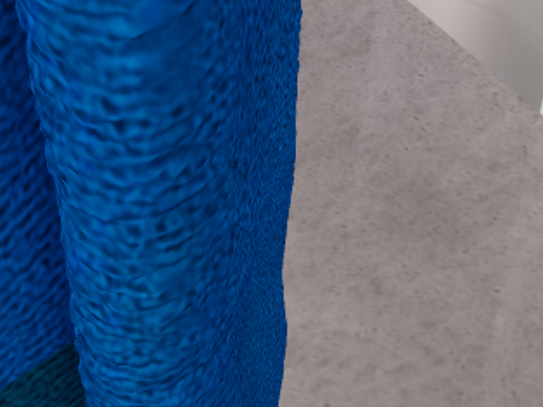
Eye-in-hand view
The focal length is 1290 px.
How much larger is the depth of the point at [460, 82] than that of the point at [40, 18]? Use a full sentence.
The point at [460, 82] is farther from the camera than the point at [40, 18] by 497 millimetres.
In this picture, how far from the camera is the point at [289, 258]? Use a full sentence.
The camera is separated from the point at [289, 258] by 524 millimetres.
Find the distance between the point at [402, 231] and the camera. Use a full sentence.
The point at [402, 231] lies at roughly 540 millimetres from the camera.
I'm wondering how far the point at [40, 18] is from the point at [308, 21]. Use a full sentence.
Measured in 3D, the distance from the point at [308, 21] to the point at [40, 18] is 538 millimetres.
